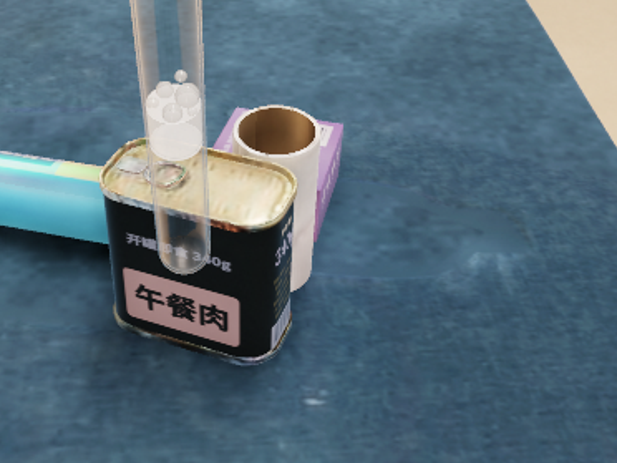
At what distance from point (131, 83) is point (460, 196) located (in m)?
0.258

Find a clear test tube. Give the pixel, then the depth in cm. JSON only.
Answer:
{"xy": [171, 55], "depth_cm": 29.0}

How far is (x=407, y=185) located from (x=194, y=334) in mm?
196

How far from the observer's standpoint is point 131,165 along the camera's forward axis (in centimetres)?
48.6

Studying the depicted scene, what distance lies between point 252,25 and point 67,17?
15.4 cm

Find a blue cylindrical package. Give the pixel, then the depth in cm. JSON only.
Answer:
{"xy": [75, 211], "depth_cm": 55.4}

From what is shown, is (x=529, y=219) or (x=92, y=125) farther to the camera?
(x=92, y=125)

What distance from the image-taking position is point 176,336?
0.514 metres

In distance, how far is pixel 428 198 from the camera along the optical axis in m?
0.629

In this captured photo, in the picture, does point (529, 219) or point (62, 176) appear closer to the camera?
point (62, 176)

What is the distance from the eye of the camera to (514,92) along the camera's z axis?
2.399 feet

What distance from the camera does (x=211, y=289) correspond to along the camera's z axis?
0.484 meters

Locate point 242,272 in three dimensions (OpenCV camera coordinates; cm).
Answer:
(-3.1, 2.0, 47.1)

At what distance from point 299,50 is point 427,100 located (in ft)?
0.375

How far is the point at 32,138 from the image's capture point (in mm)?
664

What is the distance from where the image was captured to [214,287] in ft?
1.584

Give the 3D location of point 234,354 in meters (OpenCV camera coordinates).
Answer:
(-0.038, 0.063, 0.507)

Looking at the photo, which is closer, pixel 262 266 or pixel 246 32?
pixel 262 266

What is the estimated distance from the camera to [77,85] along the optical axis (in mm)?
719
